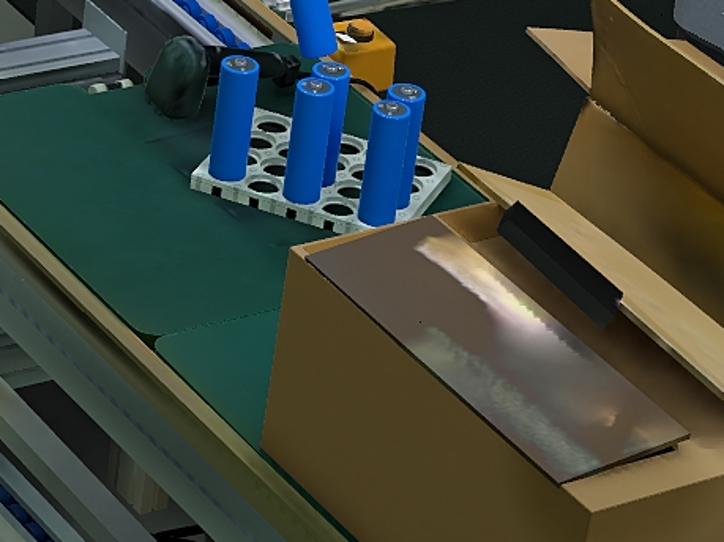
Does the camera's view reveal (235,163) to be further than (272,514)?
Yes

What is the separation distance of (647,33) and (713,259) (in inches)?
8.95

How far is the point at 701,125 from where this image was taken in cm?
387.1

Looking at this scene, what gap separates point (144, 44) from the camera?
4.739 metres

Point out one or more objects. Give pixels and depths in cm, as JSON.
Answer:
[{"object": "blue cylindrical battery", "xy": [234, 115], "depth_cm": 422.4}, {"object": "brown cardboard box", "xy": [456, 448], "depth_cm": 357.9}, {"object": "white battery holder tray", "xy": [207, 181], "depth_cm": 426.6}, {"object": "black barcode scanner", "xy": [179, 96], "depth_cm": 438.8}]

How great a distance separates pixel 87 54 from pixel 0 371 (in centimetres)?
41.5

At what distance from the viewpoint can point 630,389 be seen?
3571 mm

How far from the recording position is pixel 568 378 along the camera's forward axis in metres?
3.582

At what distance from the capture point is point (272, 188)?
4299mm

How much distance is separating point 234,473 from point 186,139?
60.5 cm

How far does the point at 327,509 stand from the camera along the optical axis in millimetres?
3783

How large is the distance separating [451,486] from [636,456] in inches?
7.52

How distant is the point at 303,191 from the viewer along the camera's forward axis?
423.5 cm

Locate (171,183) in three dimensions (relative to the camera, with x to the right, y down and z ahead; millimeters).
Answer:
(-202, -93, 4280)

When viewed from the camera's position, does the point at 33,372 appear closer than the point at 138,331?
No

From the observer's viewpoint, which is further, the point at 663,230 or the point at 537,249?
the point at 663,230

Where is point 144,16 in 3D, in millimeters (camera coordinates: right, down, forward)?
(-254, -298, 4732)

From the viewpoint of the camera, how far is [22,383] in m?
4.945
